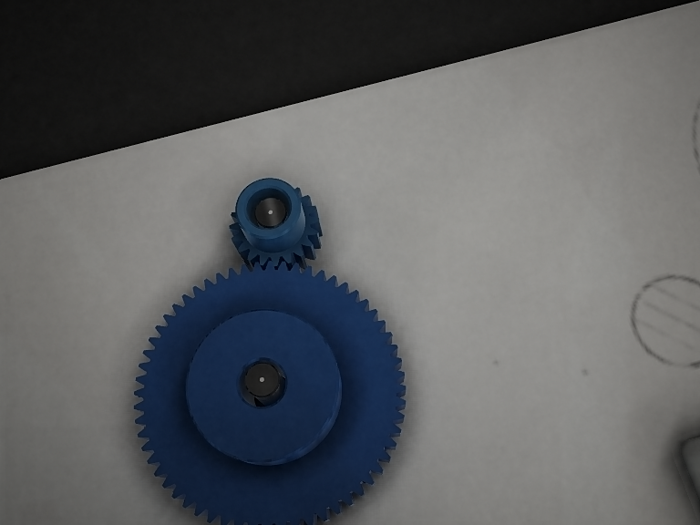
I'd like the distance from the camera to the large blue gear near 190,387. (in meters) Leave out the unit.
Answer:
0.163
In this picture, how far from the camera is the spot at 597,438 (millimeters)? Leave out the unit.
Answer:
175
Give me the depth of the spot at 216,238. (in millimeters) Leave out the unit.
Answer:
195
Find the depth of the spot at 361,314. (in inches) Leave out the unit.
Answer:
7.0
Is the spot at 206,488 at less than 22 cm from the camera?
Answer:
yep
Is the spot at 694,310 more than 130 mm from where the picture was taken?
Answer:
yep
